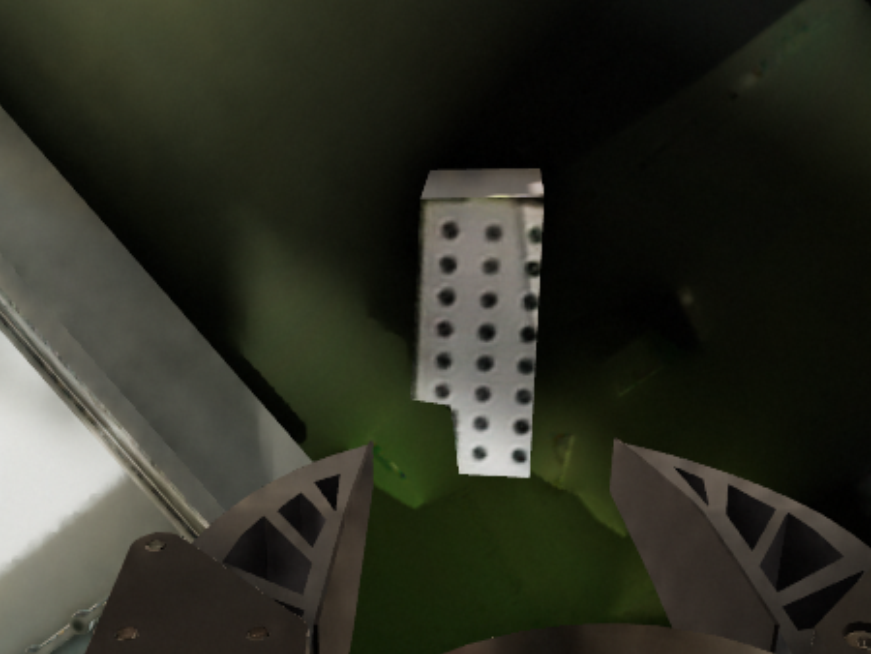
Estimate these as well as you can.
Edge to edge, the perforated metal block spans 30 millimetres.
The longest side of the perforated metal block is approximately 78 millimetres.
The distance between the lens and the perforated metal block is 251 millimetres.
